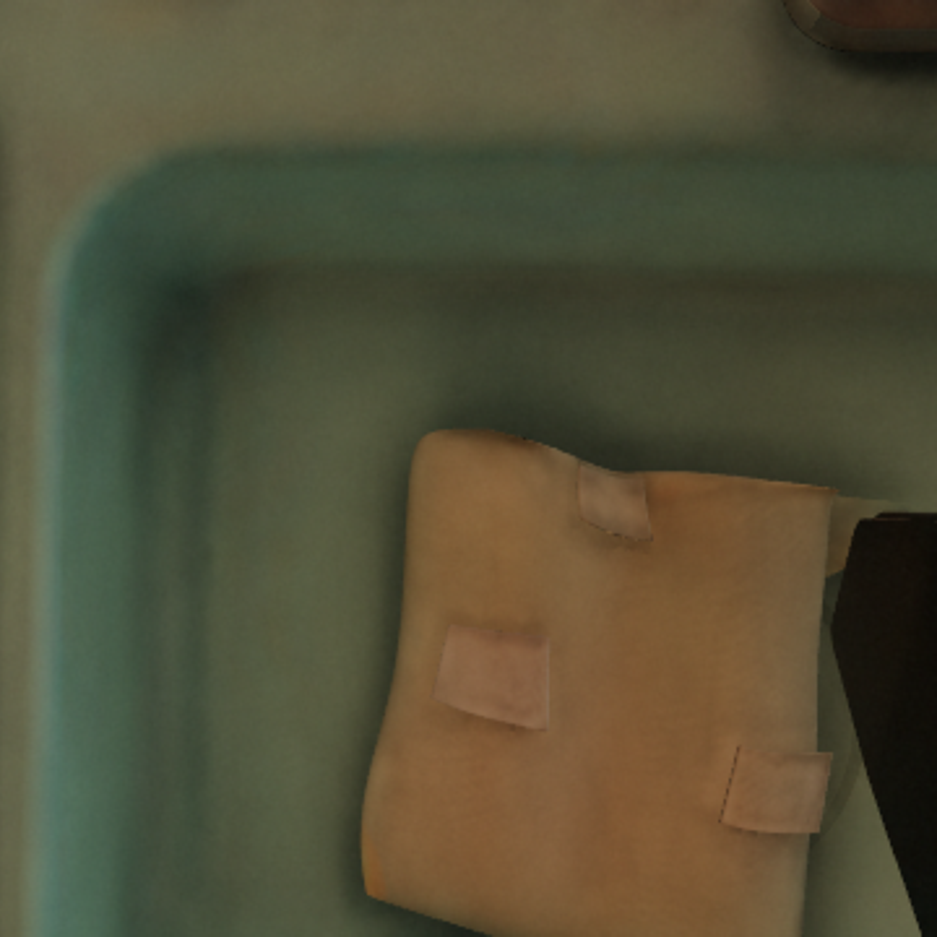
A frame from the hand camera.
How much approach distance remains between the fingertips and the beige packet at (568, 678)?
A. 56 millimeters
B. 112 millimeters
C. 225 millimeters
B. 112 millimeters
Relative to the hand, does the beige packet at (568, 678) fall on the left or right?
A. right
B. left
A. right
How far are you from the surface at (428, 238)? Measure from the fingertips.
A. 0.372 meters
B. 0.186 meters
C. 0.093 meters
B. 0.186 meters
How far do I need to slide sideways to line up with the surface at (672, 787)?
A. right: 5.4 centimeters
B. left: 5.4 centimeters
A. right: 5.4 centimeters
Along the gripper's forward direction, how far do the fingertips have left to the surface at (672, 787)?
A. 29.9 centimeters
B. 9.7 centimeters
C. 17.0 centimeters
B. 9.7 centimeters
